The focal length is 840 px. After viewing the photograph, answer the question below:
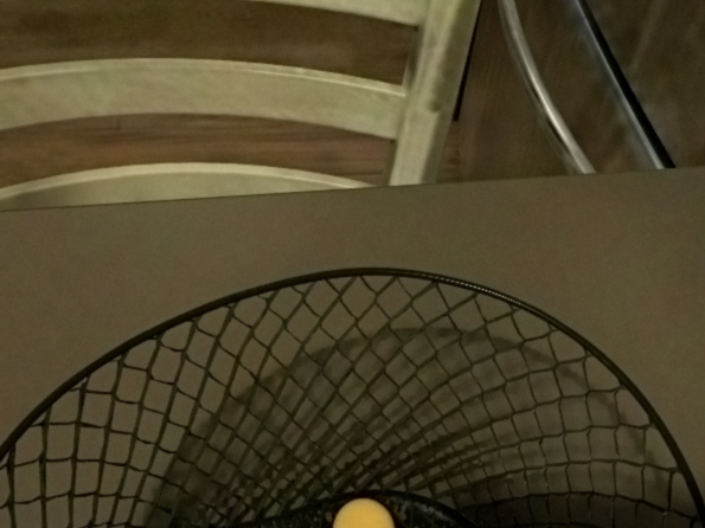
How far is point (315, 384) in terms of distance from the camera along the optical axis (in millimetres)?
367

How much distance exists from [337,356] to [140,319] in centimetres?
8.9

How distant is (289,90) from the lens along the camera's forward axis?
624mm

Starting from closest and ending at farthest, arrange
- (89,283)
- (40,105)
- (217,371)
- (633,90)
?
1. (217,371)
2. (89,283)
3. (40,105)
4. (633,90)

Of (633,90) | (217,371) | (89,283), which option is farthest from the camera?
(633,90)

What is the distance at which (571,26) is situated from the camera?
3.198 ft

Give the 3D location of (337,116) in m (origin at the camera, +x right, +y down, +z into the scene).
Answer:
(-0.011, -0.112, 0.634)

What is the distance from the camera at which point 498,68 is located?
4.304ft

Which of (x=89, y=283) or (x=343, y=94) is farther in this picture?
(x=343, y=94)

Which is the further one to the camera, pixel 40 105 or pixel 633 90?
pixel 633 90

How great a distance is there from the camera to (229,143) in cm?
172.5

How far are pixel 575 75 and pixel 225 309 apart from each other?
714mm

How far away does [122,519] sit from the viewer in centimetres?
33.0

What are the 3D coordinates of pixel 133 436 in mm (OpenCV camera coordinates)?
(-67, 53, 270)

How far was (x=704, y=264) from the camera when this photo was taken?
41.7 cm

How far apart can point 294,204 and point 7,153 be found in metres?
1.419

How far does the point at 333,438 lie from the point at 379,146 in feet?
4.685

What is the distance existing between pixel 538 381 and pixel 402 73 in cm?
159.2

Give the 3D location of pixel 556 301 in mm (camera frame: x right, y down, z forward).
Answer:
(98, 18, 399)

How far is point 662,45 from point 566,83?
0.239 meters

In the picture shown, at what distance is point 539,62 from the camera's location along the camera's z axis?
43.17 inches

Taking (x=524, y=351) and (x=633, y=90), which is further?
(x=633, y=90)

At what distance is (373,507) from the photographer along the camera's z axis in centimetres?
32.5
